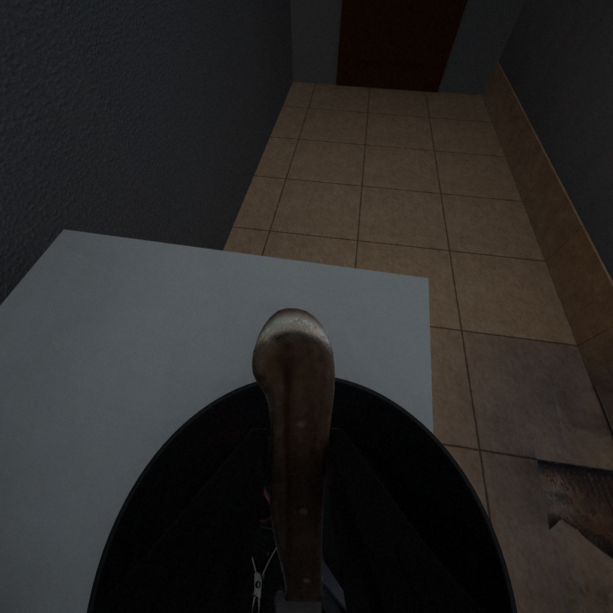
Which side would I find the silver nipper pliers on relative to my fingers, left or right?
=> left
What is the remaining forward travel for the fingers to reach the silver nipper pliers (centimetres)? Roughly is fine.
=> 9
